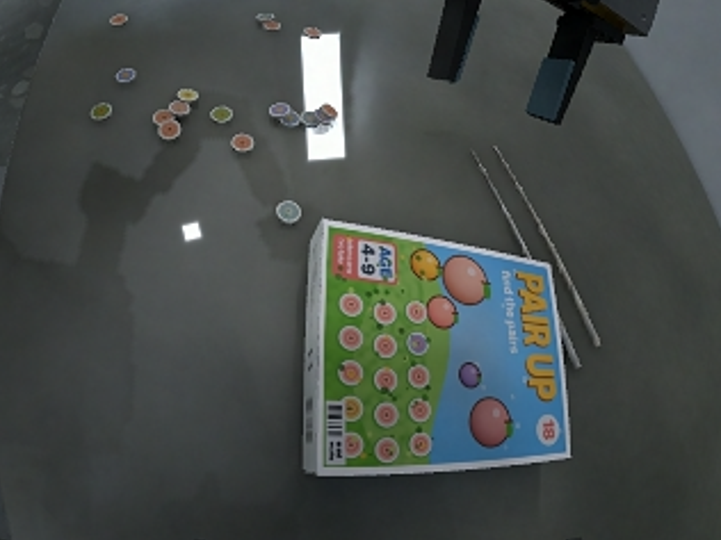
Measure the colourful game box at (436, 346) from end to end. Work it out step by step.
Real size ≈ 15.0 cm
Edges: (436, 239), (436, 471)
Apparent size = 471 − 239 = 232 px
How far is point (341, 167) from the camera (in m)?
0.320
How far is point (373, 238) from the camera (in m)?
0.270
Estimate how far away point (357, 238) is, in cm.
26.5
